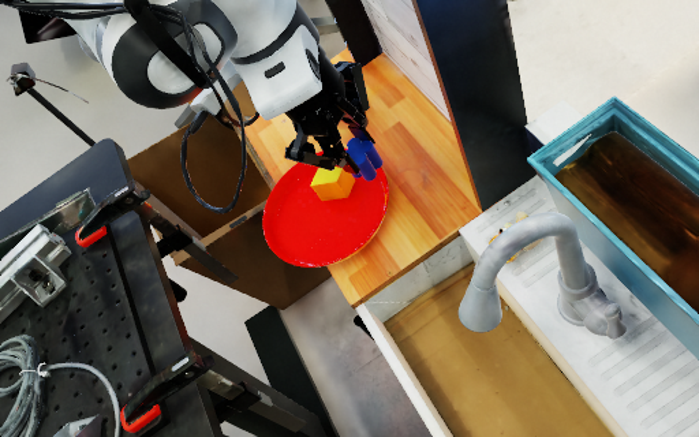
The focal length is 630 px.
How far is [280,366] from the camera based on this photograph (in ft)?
4.548

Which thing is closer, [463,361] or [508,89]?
[508,89]

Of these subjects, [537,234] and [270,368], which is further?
[270,368]

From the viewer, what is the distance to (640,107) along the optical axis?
142.2cm

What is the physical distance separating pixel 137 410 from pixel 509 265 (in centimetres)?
42.6

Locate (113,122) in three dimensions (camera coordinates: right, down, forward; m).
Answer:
(-0.807, -0.330, 2.160)

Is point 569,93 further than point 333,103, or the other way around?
point 569,93

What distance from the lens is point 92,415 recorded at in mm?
653

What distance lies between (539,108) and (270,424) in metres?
0.969

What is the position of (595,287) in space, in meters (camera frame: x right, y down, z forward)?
(0.238, 0.066, 0.608)

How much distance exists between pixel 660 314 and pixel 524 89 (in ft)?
3.597

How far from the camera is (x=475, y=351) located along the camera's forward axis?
782 mm

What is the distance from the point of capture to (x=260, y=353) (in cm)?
142.4

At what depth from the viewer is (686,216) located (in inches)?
20.49

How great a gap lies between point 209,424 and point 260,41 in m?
0.366

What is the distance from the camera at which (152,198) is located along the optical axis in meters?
1.382

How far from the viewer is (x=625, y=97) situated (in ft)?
4.757
